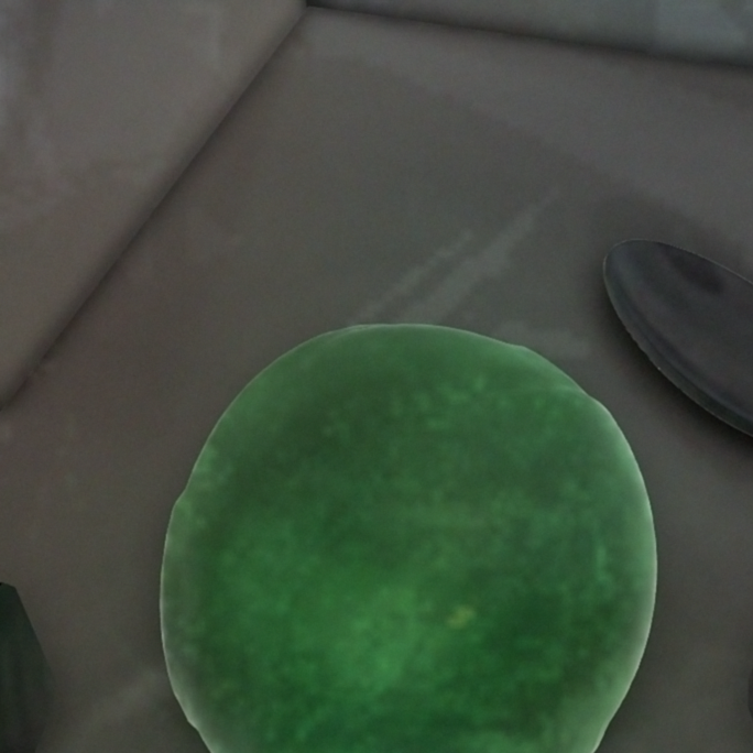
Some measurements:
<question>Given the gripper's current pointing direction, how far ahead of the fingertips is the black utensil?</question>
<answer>around 85 mm</answer>
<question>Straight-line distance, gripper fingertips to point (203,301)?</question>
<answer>around 101 mm</answer>
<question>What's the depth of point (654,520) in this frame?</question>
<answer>around 159 mm</answer>
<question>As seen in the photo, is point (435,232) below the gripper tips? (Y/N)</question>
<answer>N</answer>
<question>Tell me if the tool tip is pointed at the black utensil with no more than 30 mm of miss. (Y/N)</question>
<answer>N</answer>
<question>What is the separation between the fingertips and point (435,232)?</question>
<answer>around 113 mm</answer>
